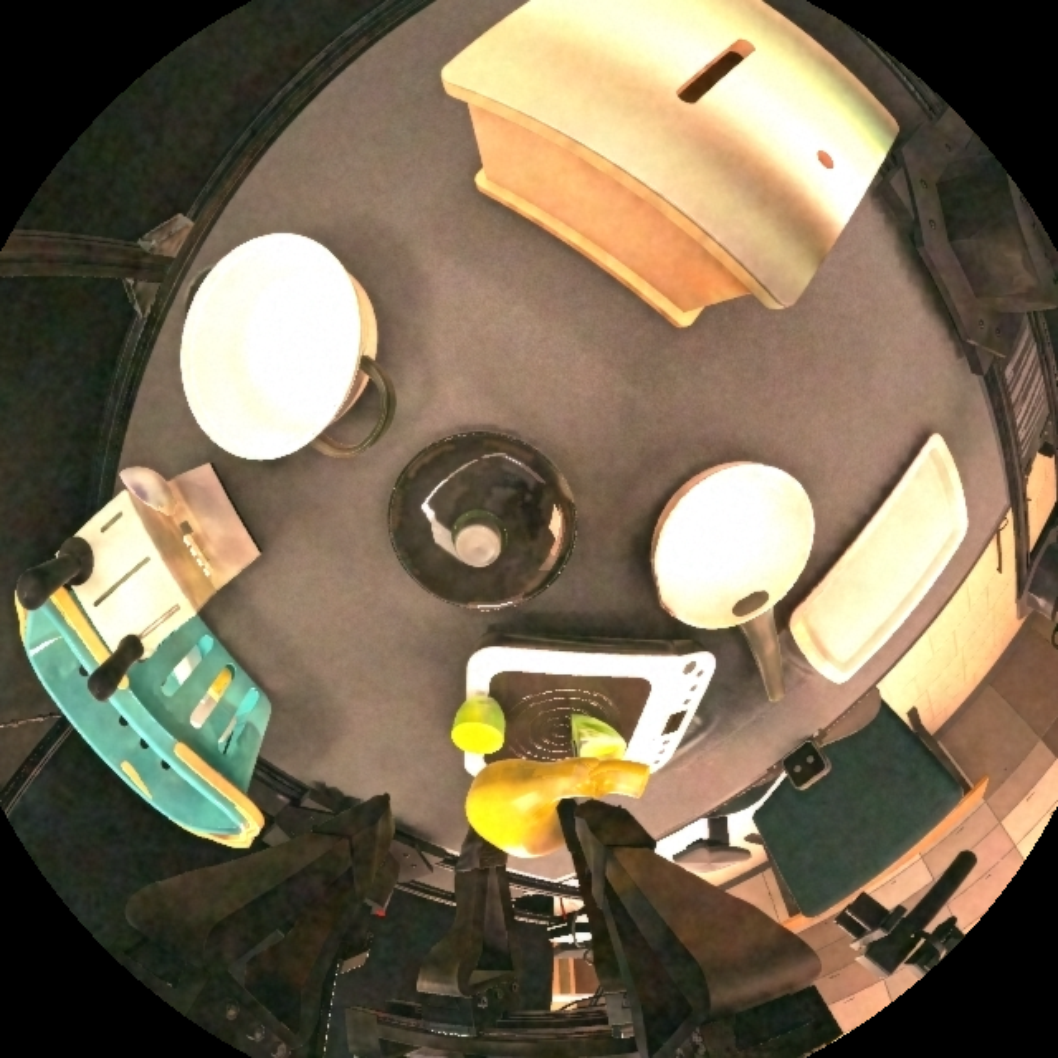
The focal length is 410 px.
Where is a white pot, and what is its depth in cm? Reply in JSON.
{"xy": [255, 309], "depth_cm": 18.9}
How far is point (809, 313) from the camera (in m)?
0.20
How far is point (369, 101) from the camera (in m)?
0.14
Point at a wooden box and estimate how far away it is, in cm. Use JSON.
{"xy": [714, 151], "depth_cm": 8.5}
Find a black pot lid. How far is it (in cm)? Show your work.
Pixel: (503, 518)
Endpoints: (388, 519), (576, 519)
Size in the image = 576 - 388 = 188 px
True size: about 11.1 cm
Depth = focal length * true size / size in the image = 410 * 11.1 / 188 = 24.2 cm
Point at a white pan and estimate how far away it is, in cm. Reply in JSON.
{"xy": [749, 509], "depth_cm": 24.6}
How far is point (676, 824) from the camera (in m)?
0.41
